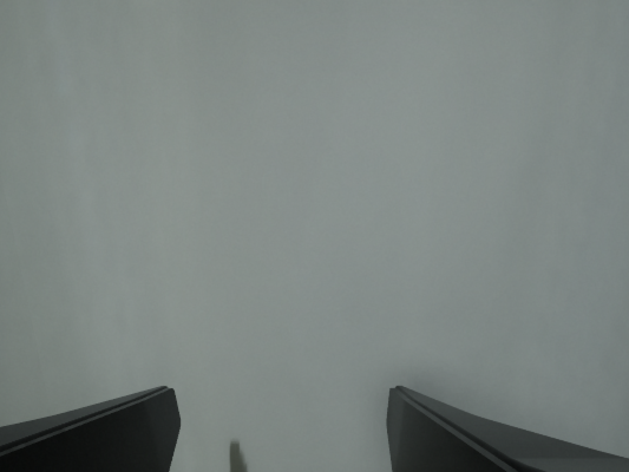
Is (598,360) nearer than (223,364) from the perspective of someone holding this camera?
Yes

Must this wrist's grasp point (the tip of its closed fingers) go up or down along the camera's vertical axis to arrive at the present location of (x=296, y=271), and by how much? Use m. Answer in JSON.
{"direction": "up", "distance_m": 0.027}

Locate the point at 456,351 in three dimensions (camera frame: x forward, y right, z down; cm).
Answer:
(10.0, 2.7, 2.2)

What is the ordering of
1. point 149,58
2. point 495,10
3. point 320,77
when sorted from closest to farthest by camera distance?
point 495,10, point 320,77, point 149,58

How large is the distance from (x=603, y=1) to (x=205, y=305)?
0.110m

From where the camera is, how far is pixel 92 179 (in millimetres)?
143

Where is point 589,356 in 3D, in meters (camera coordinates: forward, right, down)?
(0.088, 0.046, 0.020)

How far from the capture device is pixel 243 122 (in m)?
0.114

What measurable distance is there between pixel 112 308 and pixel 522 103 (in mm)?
126

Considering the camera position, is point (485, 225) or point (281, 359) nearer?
point (485, 225)

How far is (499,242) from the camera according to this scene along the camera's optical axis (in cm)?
8.9

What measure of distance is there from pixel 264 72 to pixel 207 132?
22 mm

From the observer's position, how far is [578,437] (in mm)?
94

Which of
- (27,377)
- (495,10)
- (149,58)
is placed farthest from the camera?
(27,377)

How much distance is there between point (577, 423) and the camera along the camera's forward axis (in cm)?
9.3

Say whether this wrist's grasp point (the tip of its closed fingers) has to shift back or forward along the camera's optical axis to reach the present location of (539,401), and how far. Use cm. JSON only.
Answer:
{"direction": "back", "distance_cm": 1.7}

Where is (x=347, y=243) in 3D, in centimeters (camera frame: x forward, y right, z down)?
(10.8, 0.7, 0.2)

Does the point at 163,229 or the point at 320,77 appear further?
the point at 163,229

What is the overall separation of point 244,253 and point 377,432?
0.051 meters

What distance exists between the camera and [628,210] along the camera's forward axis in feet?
0.259

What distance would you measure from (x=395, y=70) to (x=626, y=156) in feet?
0.127

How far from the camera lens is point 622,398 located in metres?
0.091

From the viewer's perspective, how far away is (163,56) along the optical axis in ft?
0.402

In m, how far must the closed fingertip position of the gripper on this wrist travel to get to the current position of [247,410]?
0.038

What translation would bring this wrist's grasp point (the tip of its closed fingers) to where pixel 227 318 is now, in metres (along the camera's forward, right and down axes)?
(0.027, -0.016, -0.014)

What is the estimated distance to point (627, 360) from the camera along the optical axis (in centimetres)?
8.9

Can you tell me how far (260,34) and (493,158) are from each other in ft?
0.172
